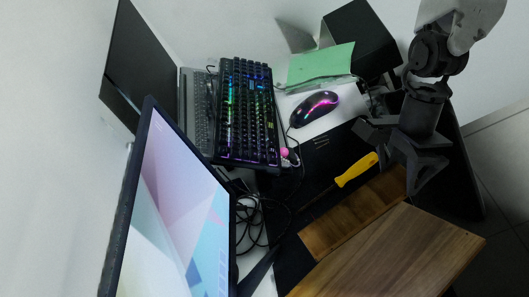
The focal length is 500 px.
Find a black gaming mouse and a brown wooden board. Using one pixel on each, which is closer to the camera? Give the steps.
Black gaming mouse: pixel (302, 113), depth ≈ 127.5 cm
Brown wooden board: pixel (360, 203), depth ≈ 81.9 cm
Comparison: 81.9 < 127.5
Answer: brown wooden board
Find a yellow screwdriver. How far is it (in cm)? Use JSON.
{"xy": [373, 157], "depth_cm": 107.2}
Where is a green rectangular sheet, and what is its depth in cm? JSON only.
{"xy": [332, 61], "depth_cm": 141.4}
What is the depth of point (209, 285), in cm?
85.7
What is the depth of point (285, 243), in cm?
105.7
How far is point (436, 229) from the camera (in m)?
0.870
